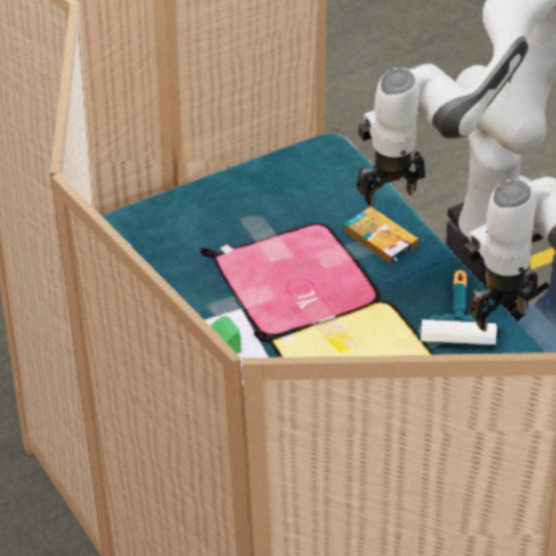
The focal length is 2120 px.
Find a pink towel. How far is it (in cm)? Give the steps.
Location: (318, 268)
Edge pixels: (229, 287), (364, 244)
Size in pixels = √((364 − 229)² + (287 − 244)²) = 142 px
Real size ≈ 33.0 cm
Distance from the camera = focal length × real size / size in pixels = 2120 × 33.0 / 142 = 492.7 cm
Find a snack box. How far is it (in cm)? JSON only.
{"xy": [378, 228], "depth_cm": 477.3}
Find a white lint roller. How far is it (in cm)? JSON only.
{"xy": [444, 325], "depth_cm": 450.3}
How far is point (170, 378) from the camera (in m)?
3.412
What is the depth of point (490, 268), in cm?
402.5
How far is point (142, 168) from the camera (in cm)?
492.9
